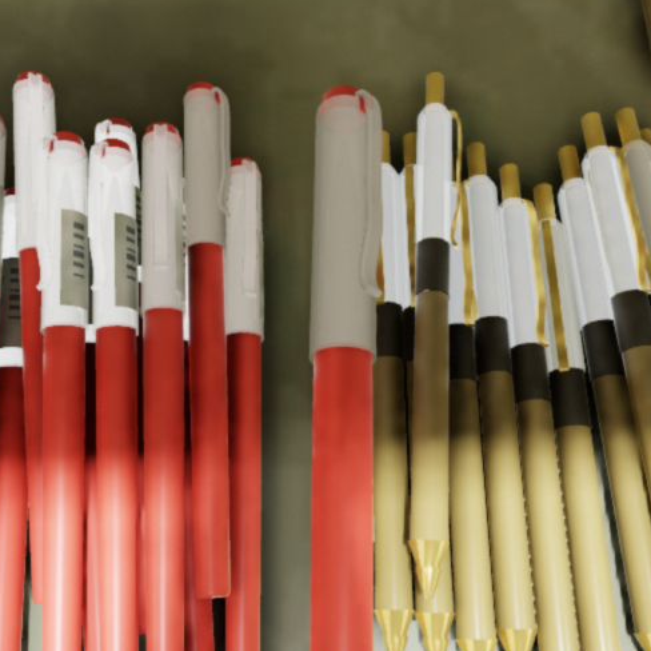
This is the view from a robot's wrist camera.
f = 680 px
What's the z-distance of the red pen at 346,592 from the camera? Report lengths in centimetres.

About 9.1cm

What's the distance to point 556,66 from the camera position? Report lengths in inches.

About 8.8in

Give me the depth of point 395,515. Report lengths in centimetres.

About 15.8cm

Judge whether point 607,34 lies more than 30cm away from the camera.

No

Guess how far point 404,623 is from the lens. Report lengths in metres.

About 0.150m

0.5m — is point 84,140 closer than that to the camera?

Yes

